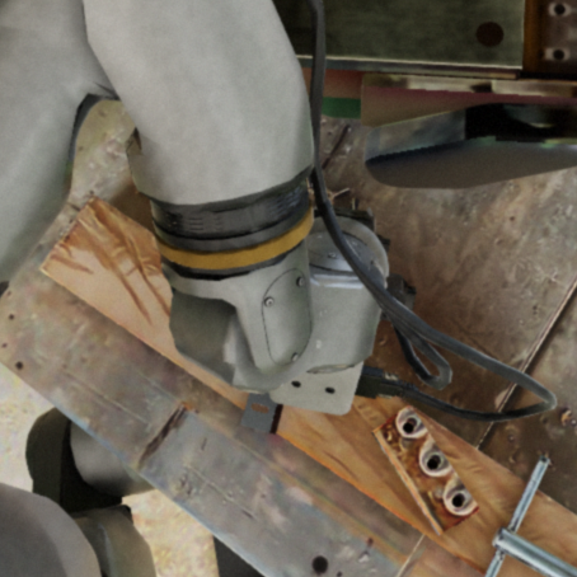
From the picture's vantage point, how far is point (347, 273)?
14.13 inches

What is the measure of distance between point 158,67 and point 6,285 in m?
0.105

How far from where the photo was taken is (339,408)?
482mm

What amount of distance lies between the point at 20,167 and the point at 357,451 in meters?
0.319

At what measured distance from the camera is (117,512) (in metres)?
0.632

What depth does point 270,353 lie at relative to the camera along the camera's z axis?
322mm

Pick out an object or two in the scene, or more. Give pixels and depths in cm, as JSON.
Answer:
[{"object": "brown wooden batten", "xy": [351, 439], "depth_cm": 51.4}, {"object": "electric planer", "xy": [567, 23], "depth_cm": 42.0}, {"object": "rusty brown clamp plate", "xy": [432, 478], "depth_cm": 50.1}]

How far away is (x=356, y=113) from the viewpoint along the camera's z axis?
1.626ft

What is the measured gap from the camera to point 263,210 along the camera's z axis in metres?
0.288

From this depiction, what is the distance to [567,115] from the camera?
408 millimetres

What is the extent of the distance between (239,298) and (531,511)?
287 mm

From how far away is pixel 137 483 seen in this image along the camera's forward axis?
661 millimetres

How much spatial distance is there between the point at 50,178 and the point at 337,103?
0.835 ft

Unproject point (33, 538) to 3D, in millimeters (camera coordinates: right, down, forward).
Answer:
(-110, 107, 353)

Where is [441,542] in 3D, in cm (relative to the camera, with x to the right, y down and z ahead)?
(9.3, 15.3, 50.0)
